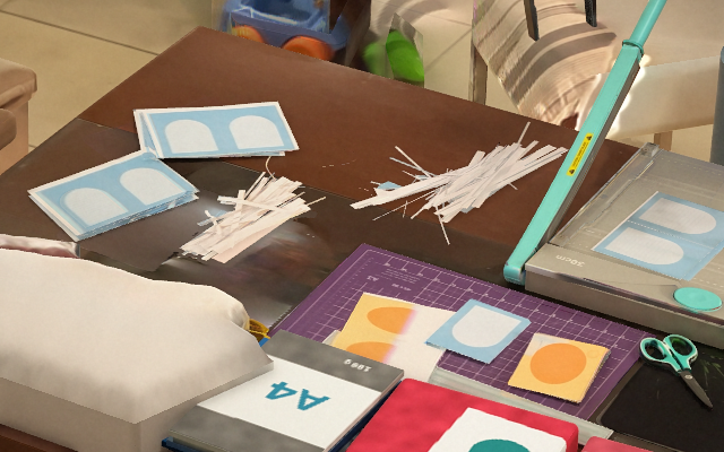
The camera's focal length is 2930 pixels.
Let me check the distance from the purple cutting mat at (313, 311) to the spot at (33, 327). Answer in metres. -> I'd say 0.43 m.
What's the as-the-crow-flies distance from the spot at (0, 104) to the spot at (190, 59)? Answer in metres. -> Straight line: 0.79 m.
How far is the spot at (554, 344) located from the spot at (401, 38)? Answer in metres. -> roughly 2.29 m
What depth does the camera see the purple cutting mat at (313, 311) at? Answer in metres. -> I'd estimate 3.97 m.
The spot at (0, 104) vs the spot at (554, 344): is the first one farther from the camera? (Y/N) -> Y.
